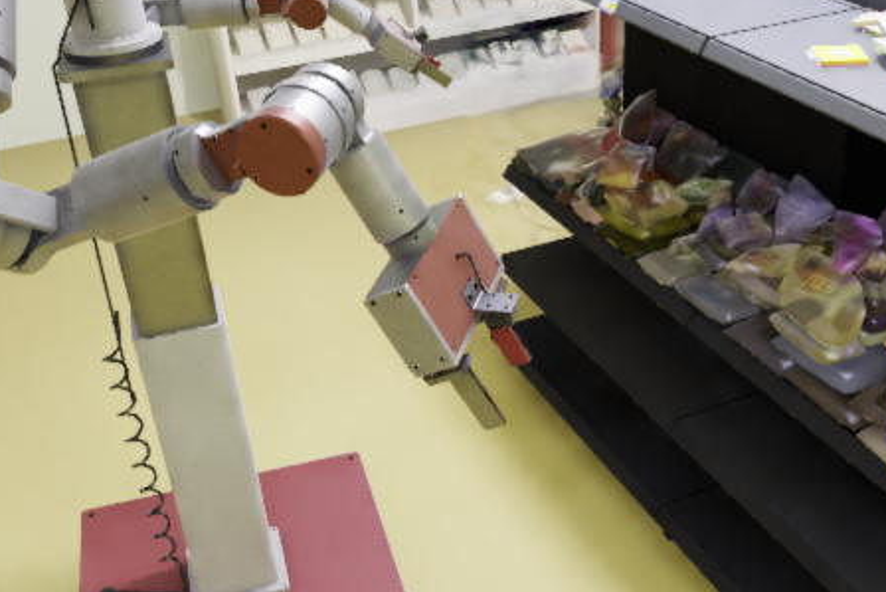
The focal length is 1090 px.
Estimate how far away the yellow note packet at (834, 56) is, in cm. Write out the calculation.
Physical span ~ 9.2 cm
Opposite edges: (809, 56), (868, 56)
Apparent span = 868 - 809 = 59 px
Distance from the camera = focal length * physical span / apparent span = 1090 * 9.2 / 59 = 170.0 cm
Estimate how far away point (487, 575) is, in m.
2.460
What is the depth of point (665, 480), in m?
2.540
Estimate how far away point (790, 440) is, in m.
2.273
